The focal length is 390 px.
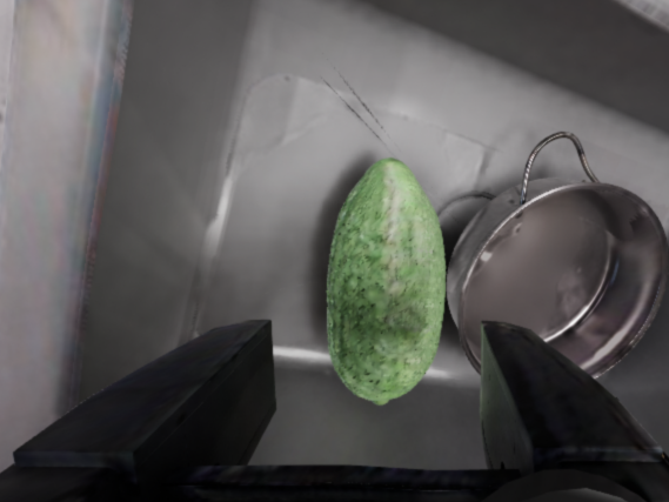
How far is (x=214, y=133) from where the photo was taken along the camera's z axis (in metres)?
0.130

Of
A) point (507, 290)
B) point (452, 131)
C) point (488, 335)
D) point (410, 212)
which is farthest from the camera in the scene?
point (507, 290)

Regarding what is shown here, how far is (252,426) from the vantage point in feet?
0.300

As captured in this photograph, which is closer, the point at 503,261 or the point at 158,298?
the point at 158,298

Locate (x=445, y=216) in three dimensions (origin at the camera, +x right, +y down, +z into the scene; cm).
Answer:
(4.9, -1.5, 15.9)

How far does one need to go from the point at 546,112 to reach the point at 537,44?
4.5 cm

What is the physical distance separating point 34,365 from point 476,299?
145mm

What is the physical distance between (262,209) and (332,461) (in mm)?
91

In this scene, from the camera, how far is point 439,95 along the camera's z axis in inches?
5.54

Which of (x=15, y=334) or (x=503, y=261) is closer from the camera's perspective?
(x=15, y=334)

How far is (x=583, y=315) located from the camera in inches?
6.98

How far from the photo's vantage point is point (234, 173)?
149 millimetres

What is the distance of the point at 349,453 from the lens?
0.474ft

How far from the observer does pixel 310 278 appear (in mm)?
167

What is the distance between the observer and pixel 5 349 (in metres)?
0.093

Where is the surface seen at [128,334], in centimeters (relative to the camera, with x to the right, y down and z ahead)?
(-4.9, 2.1, 11.7)

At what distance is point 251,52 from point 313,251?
0.242ft
